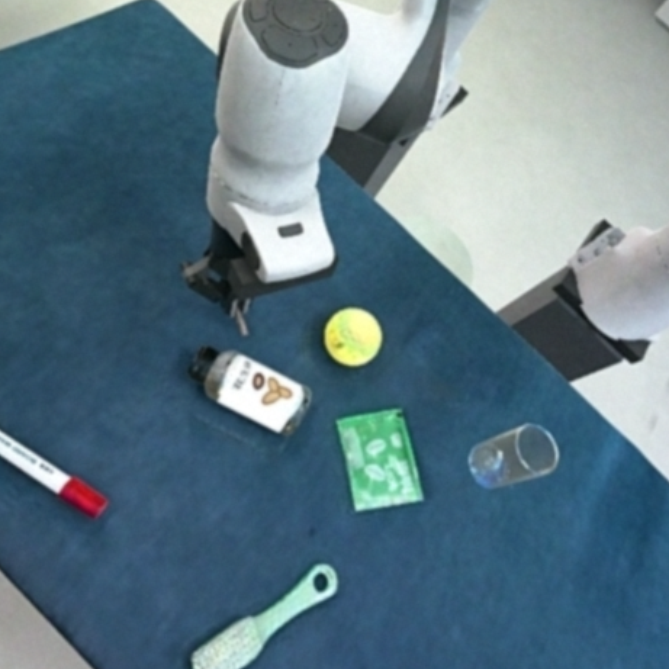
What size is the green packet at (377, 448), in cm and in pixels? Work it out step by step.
True size ≈ 10.3 cm
Edges: (370, 413), (389, 504)
Size in the image = √((389 - 370)² + (504 - 413)²) = 93 px
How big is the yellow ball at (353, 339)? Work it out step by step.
True size ≈ 6.5 cm
Edges: (353, 309), (353, 365)
Size in the image = 365 - 309 = 56 px
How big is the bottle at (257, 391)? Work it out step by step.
True size ≈ 10.7 cm
Edges: (211, 368), (303, 414)
Size in the image = √((303 - 211)² + (414 - 368)²) = 103 px
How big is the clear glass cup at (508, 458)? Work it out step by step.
True size ≈ 10.9 cm
Edges: (470, 471), (555, 443)
Size in the image = √((555 - 470)² + (471 - 443)²) = 89 px
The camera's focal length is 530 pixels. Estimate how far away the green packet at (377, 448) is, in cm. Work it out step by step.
Distance from the camera = focal length · true size / size in the image = 530 · 10.3 / 93 = 58.7 cm
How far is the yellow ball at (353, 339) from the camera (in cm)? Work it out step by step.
Distance from the camera = focal length · true size / size in the image = 530 · 6.5 / 56 = 61.5 cm
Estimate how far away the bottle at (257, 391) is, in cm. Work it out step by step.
Distance from the camera = focal length · true size / size in the image = 530 · 10.7 / 103 = 55.1 cm
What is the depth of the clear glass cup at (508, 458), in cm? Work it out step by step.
Distance from the camera = focal length · true size / size in the image = 530 · 10.9 / 89 = 64.9 cm
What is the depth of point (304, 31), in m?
0.332
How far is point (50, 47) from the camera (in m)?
0.715
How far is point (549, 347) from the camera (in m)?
0.911
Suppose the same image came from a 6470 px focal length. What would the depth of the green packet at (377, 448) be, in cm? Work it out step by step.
Distance from the camera = focal length · true size / size in the image = 6470 · 10.3 / 93 = 716.6 cm
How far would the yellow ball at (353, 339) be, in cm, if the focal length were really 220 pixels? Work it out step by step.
Distance from the camera = focal length · true size / size in the image = 220 · 6.5 / 56 = 25.5 cm
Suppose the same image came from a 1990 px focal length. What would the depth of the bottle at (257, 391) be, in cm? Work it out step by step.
Distance from the camera = focal length · true size / size in the image = 1990 · 10.7 / 103 = 206.7 cm
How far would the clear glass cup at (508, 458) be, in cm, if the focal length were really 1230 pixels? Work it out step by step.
Distance from the camera = focal length · true size / size in the image = 1230 · 10.9 / 89 = 150.6 cm
